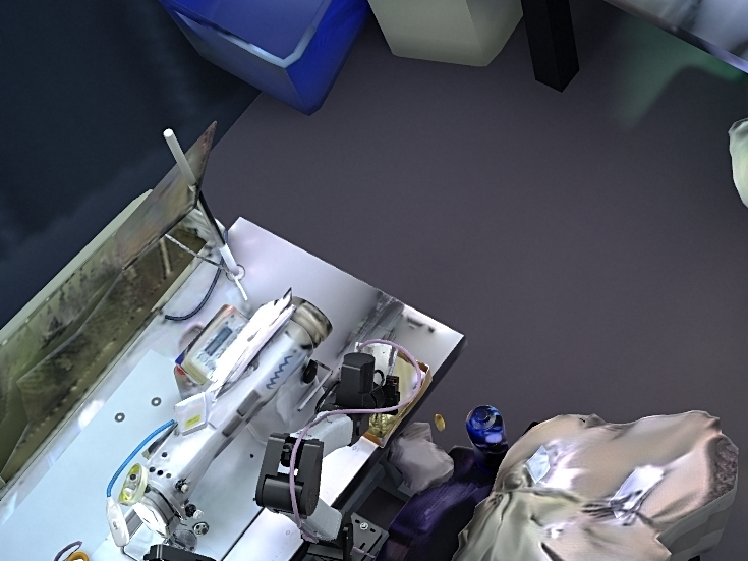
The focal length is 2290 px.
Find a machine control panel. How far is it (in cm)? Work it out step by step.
Pixel: (215, 345)
Endpoints: (189, 378), (244, 314)
Apparent span = √((244 − 189)² + (378 − 314)²) = 84 px
Real span ≈ 15.4 cm
Depth = focal length × real span ÷ apparent span = 2290 × 15.4 ÷ 84 = 419.8 cm
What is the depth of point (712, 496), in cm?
436.9
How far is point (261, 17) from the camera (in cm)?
583.3
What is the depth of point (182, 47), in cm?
583.3
